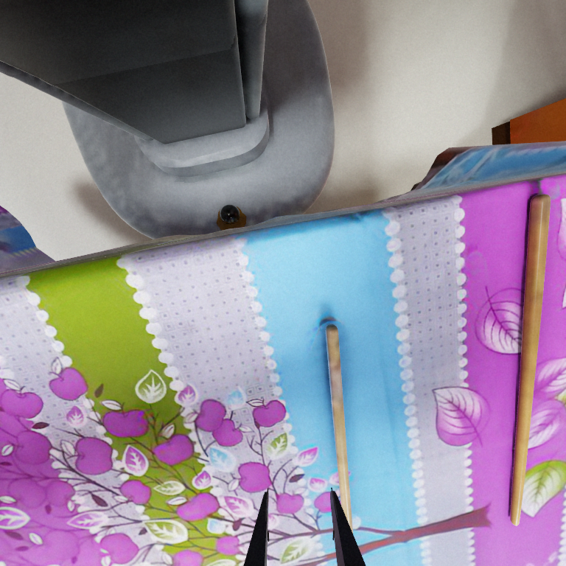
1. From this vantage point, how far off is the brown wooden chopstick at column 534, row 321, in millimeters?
138 millimeters
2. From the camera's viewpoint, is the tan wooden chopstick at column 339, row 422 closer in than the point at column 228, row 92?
Yes
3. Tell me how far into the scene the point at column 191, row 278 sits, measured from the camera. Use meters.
0.123 meters
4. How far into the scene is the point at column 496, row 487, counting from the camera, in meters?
0.177 meters
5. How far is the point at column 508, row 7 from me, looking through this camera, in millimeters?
708 millimeters
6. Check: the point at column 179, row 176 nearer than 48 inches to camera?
Yes
